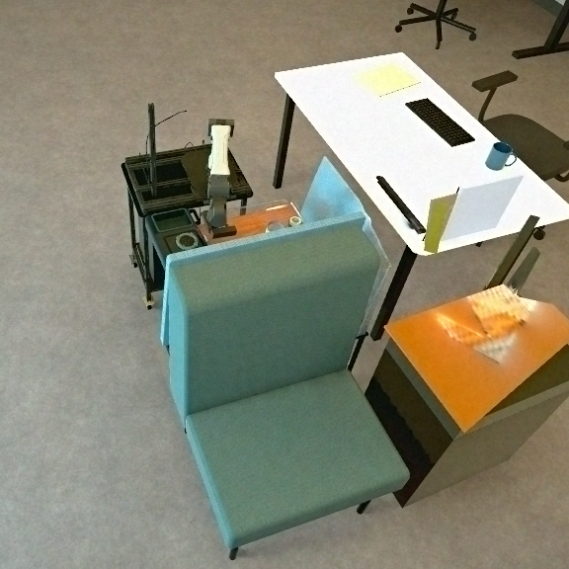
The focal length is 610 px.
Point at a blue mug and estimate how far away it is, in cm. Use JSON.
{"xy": [499, 154], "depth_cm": 255.1}
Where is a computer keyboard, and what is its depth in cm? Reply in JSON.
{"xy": [421, 109], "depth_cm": 287.2}
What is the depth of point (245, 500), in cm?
193.9
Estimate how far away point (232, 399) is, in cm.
218.1
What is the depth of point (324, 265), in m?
1.850
